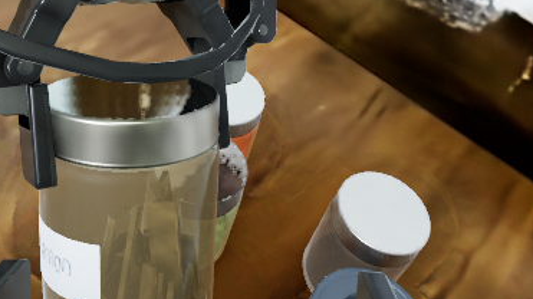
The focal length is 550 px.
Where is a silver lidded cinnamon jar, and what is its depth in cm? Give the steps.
Position in the image: (145, 222)
Edges: (40, 252), (215, 252)
Apparent span = 215 − 40 = 175 px
Actual span ≈ 6.8 cm
Distance from the camera = focal length × actual span ÷ apparent span = 550 × 6.8 ÷ 175 = 21.4 cm
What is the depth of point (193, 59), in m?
0.159
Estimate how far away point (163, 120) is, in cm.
19.1
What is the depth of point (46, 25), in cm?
18.8
